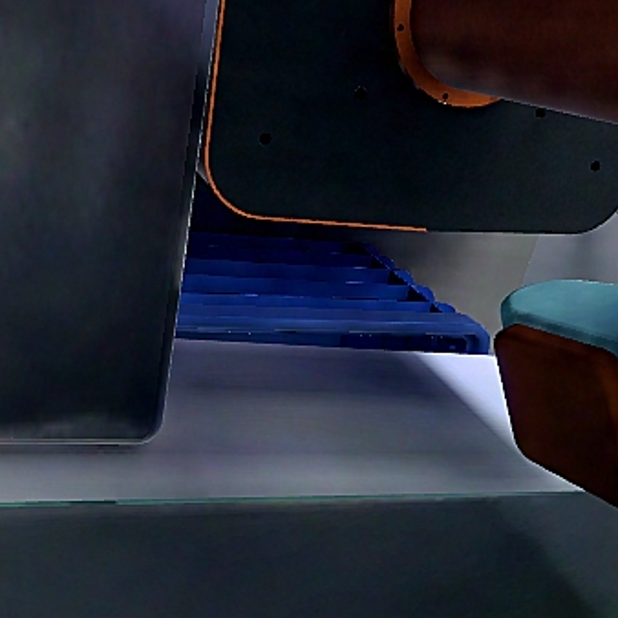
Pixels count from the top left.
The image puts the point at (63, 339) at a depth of 0.160 m.
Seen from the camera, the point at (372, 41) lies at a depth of 0.661 m.
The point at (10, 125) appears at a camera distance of 0.136 m.
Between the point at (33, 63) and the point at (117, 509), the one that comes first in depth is the point at (33, 63).
